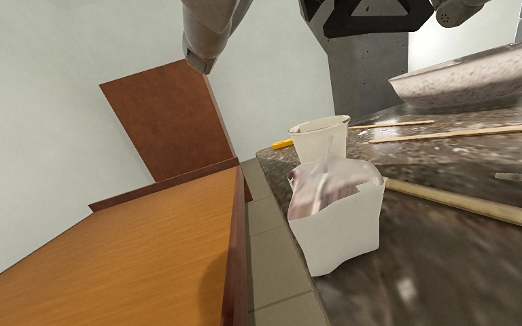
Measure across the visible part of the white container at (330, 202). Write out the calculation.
Physical size ≈ 4.2 cm
Endpoints: (288, 221), (383, 181)
Apparent size = sqrt((383 - 288)^2 + (221 - 181)^2) = 103 px
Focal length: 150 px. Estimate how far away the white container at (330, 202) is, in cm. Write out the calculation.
Depth = focal length * physical size / apparent size = 150 * 4.2 / 103 = 6.1 cm
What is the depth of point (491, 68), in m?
0.181
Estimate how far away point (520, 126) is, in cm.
12.8
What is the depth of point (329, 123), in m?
0.173
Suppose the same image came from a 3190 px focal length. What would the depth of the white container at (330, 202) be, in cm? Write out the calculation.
Depth = focal length * physical size / apparent size = 3190 * 4.2 / 103 = 130.1 cm
